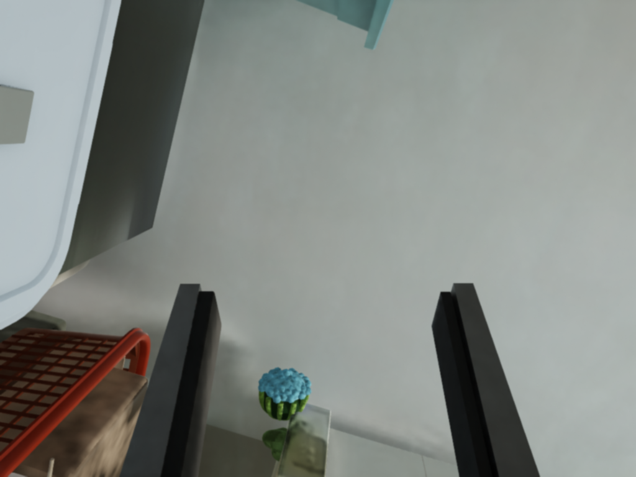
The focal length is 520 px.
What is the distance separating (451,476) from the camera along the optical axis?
45.6 centimetres

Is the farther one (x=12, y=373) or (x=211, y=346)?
(x=12, y=373)

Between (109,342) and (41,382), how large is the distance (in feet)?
0.229

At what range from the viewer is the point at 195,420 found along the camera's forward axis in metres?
0.091

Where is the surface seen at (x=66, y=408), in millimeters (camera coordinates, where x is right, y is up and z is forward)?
(-132, -89, 273)

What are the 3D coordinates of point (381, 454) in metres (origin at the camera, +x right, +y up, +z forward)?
(0.056, -0.190, 0.458)

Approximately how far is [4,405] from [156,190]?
22.0 centimetres

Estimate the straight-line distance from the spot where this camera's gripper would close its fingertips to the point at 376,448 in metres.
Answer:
0.398

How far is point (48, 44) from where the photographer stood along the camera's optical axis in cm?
20.2

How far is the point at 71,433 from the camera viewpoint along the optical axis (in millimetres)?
287

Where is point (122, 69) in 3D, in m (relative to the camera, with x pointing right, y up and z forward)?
(-0.119, 0.103, 0.317)

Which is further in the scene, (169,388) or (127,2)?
(127,2)

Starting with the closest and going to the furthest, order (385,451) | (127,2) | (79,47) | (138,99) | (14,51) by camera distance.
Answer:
(14,51) → (79,47) → (127,2) → (138,99) → (385,451)

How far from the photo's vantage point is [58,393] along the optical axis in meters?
0.289

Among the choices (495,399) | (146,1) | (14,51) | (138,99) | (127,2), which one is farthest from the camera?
(138,99)

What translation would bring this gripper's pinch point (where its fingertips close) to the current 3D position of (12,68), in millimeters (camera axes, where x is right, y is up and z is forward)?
(-110, 75, 74)

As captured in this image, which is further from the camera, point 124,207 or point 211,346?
point 124,207

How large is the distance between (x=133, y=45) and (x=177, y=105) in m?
0.117

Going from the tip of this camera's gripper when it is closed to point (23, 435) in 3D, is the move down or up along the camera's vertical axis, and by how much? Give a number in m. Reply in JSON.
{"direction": "down", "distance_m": 0.078}

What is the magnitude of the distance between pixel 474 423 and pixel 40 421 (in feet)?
0.799

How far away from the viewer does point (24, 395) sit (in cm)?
29.4

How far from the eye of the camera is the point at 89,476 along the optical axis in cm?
29.0

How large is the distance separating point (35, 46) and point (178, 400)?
0.166 meters

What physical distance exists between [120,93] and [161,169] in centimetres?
12.7

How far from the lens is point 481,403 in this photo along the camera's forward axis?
89 mm

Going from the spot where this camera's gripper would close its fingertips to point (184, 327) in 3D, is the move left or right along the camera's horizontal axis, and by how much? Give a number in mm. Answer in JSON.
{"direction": "left", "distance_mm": 27}

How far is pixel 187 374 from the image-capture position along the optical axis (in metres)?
0.093
